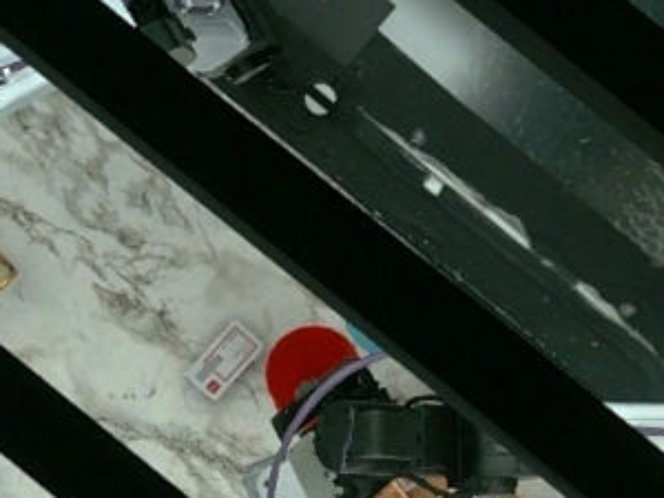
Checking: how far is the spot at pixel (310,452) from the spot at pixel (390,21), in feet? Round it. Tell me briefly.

Looks like 2 feet.

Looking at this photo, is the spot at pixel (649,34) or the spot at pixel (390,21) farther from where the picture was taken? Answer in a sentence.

My answer is the spot at pixel (390,21).

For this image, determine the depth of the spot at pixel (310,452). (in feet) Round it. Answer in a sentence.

That's 12 feet.

